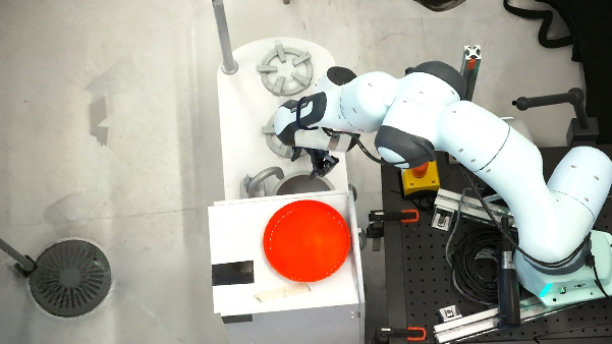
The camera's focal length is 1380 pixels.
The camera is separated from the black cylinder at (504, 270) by 2.89 metres.
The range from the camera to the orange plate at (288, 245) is 2.89 metres.
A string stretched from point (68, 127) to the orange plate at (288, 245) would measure 1.25 metres.
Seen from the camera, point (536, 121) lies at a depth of 3.88 metres.
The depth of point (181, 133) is 3.91 metres.
